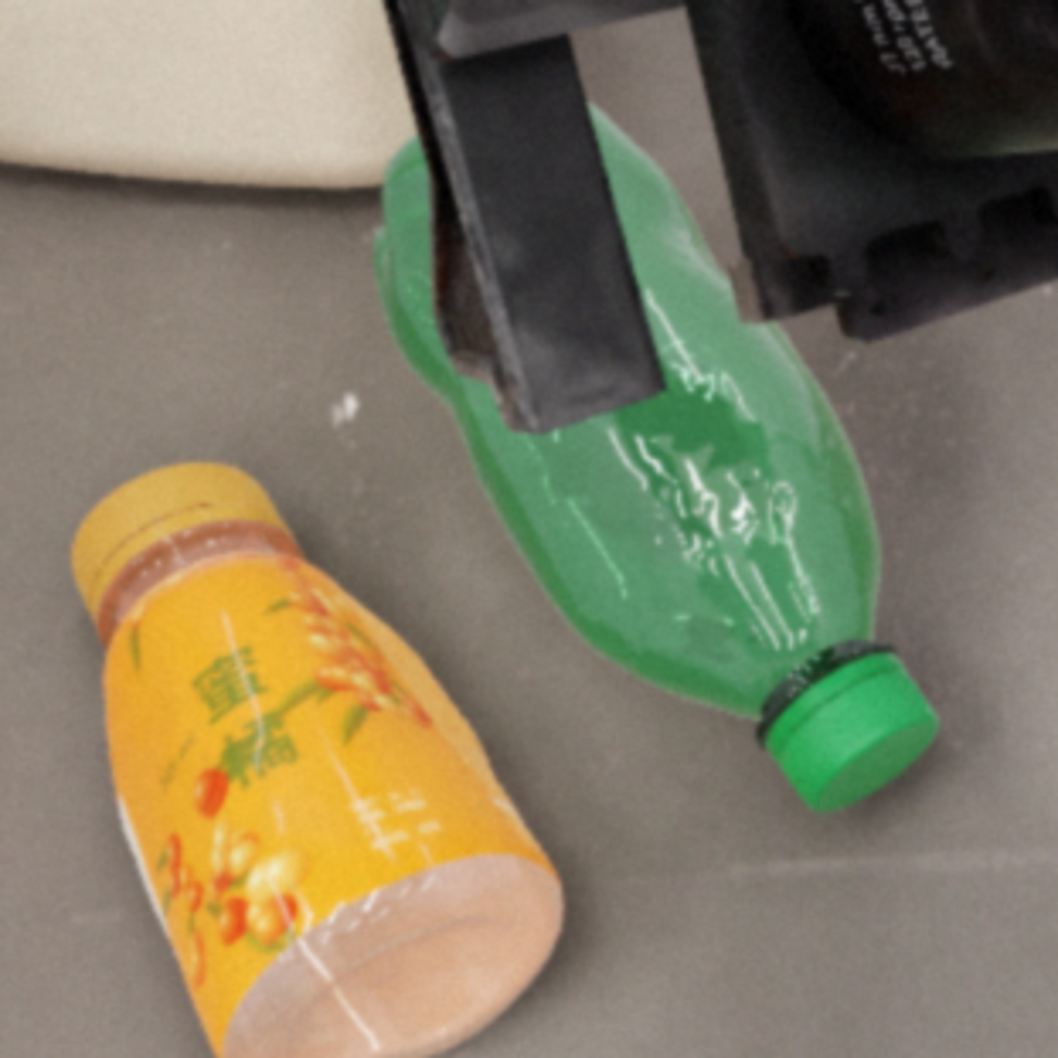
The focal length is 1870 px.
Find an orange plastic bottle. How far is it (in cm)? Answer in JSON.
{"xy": [246, 784], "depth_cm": 30.5}
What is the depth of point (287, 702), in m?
0.314
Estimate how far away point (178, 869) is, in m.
0.317
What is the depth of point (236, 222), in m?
0.448
